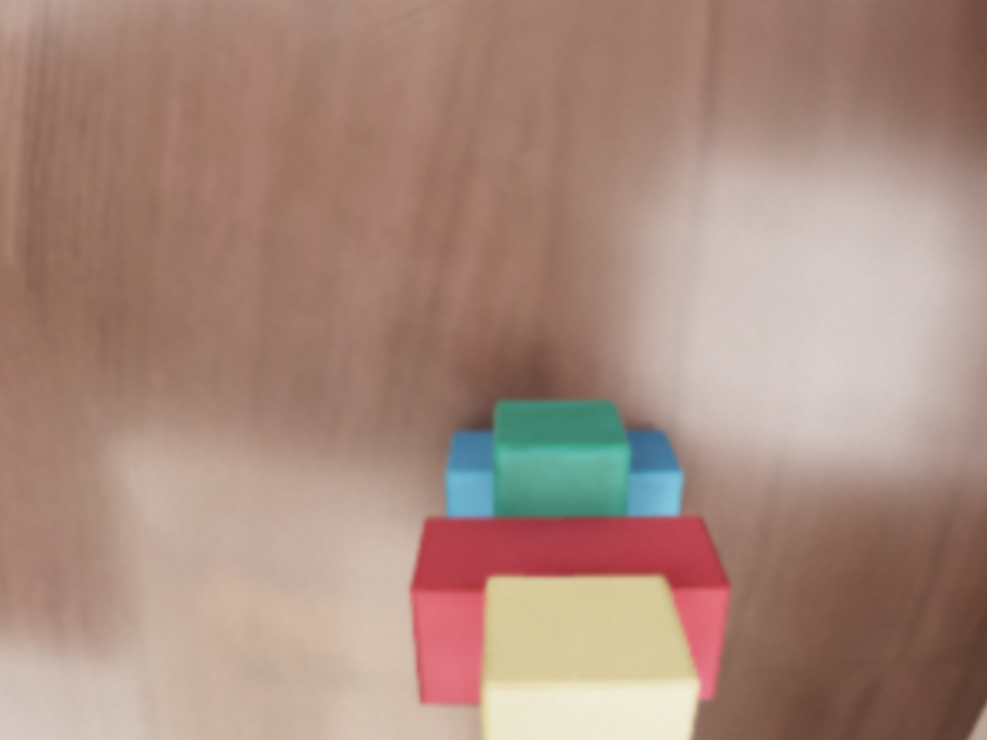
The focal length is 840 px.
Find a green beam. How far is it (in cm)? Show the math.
Pixel: (535, 435)
Edges: (494, 458), (629, 458)
Size in pixels = 629 - 494 = 135 px
Real size ~ 2.8 cm
Depth = focal length * real size / size in pixels = 840 * 2.8 / 135 = 17.4 cm
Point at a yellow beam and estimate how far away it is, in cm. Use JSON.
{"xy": [618, 721], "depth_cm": 10.6}
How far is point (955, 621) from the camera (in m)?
0.260
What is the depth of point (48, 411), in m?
0.235
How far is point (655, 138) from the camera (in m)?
0.204
